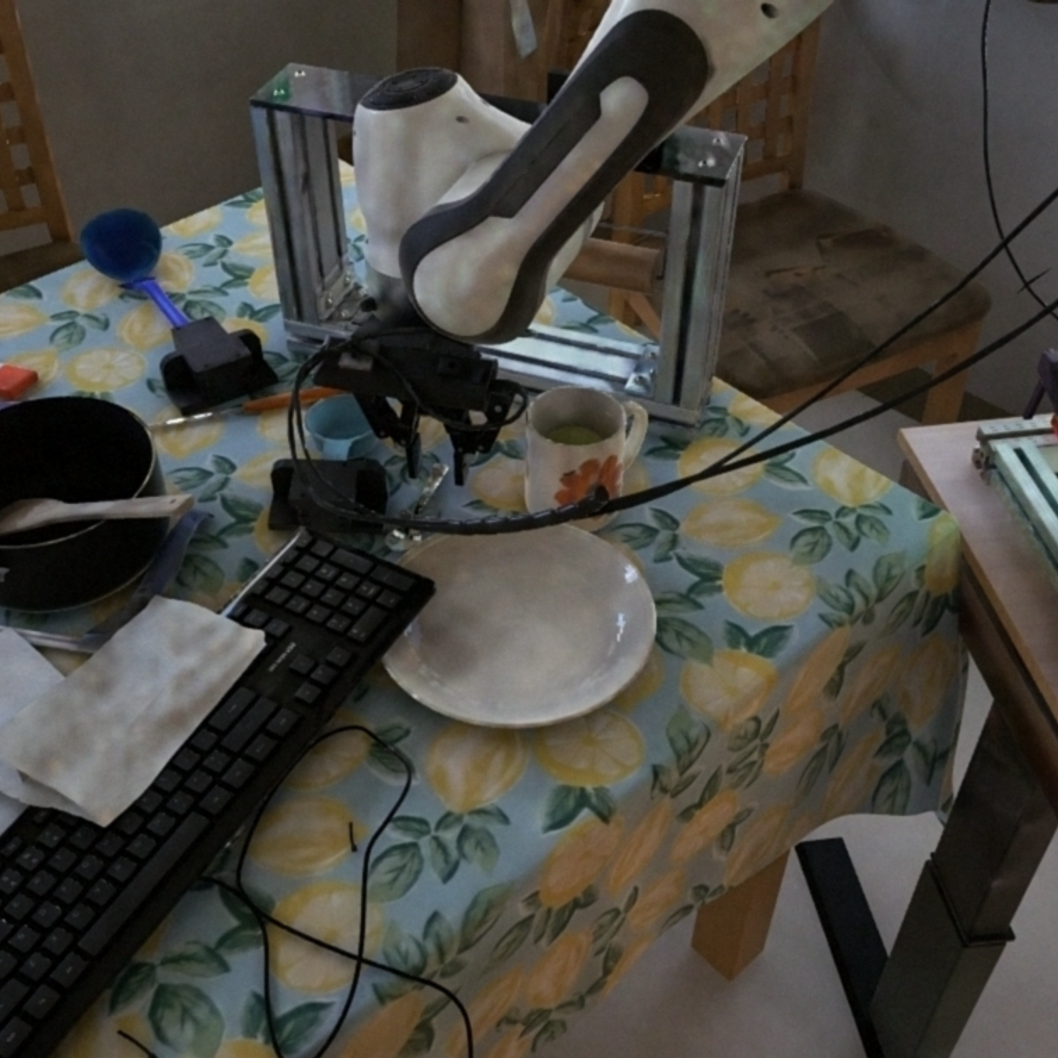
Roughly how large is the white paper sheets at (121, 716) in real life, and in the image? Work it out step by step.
True size: about 19.3 cm
Edges: (23, 803), (232, 620)
Size in pixels = sqrt((232 - 23)^2 + (803 - 620)^2) = 278 px
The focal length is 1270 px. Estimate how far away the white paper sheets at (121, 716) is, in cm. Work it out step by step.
Depth = focal length * true size / size in pixels = 1270 * 19.3 / 278 = 88.2 cm
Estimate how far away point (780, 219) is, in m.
2.028
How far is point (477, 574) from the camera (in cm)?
103.8
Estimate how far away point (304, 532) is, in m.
1.032
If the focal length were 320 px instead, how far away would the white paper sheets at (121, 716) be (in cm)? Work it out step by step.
Depth = focal length * true size / size in pixels = 320 * 19.3 / 278 = 22.2 cm
